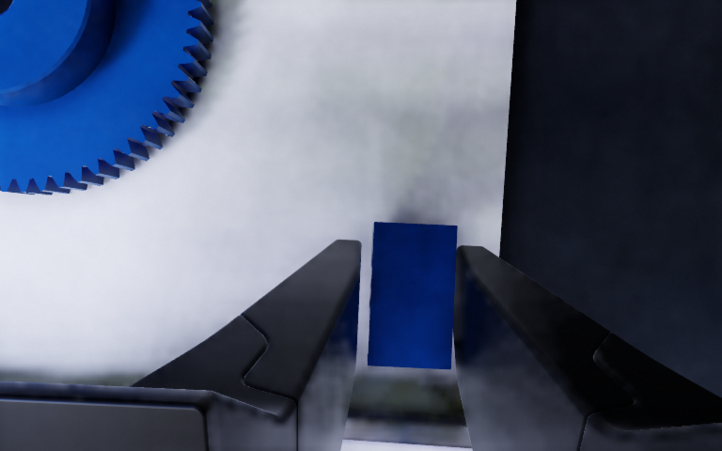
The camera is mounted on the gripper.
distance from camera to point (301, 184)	12.5 cm
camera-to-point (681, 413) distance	5.8 cm
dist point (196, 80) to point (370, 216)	4.1 cm
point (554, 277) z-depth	13.1 cm
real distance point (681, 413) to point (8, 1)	12.2 cm
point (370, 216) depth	12.5 cm
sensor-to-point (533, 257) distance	13.1 cm
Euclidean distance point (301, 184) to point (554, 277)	5.2 cm
